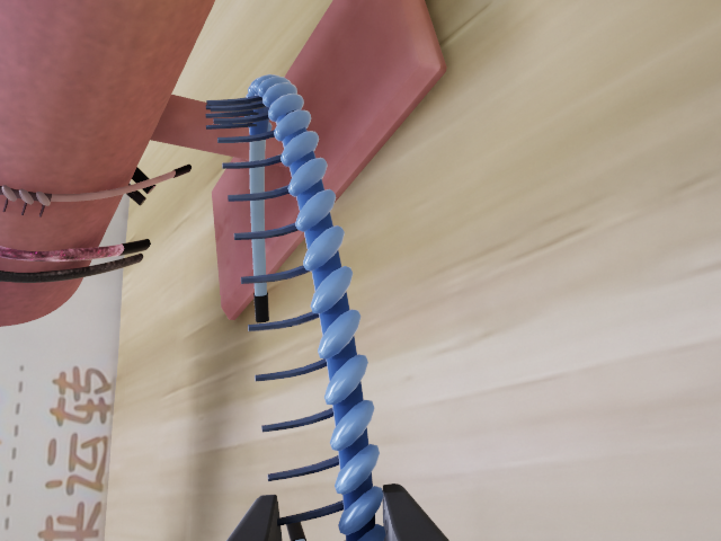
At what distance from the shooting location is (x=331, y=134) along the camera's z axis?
38.3cm

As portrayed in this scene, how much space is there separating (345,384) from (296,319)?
0.043 ft

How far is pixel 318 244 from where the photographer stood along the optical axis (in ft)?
0.367

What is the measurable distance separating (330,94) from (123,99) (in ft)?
0.416

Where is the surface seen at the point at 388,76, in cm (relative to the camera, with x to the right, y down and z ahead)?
(1.3, -9.3, 34.3)

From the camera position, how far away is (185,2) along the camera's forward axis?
0.272 m

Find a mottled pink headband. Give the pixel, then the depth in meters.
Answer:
(108, 251), 0.392 meters

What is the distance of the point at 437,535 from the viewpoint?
93 millimetres

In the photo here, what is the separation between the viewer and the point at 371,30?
0.363 m

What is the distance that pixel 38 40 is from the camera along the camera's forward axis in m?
0.260

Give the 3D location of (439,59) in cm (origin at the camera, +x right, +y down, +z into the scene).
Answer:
(3.6, -9.5, 32.1)

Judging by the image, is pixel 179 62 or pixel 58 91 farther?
pixel 179 62

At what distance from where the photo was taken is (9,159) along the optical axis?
12.00 inches

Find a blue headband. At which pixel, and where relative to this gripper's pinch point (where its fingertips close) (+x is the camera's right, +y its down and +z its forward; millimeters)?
(352, 434), offset (3, -16, -10)

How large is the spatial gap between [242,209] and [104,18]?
0.726 ft

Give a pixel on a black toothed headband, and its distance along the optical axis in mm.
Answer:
(59, 275), 386 mm

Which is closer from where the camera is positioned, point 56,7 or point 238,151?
point 56,7

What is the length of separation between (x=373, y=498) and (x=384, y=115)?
258 mm

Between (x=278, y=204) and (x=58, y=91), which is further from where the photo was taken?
(x=278, y=204)

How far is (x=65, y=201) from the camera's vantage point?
333 millimetres
